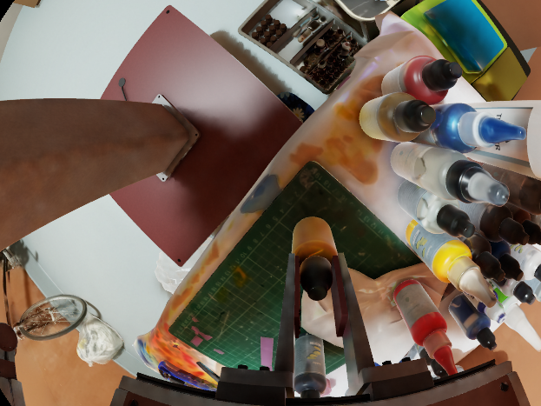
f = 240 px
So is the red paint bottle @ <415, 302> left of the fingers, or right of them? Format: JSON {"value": "right"}
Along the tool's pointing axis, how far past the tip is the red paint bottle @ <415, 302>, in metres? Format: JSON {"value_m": 0.021}
